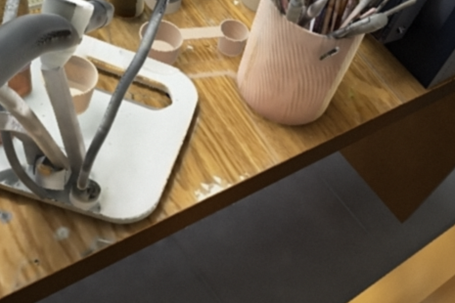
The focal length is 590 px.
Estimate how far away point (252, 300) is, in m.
1.224
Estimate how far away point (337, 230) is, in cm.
136.8
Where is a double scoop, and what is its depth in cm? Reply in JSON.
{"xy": [169, 48], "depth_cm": 48.4}
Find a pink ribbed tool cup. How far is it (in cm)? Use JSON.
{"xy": [295, 87], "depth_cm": 44.1}
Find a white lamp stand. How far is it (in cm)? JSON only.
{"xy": [137, 141], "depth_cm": 42.2}
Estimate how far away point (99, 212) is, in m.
0.386
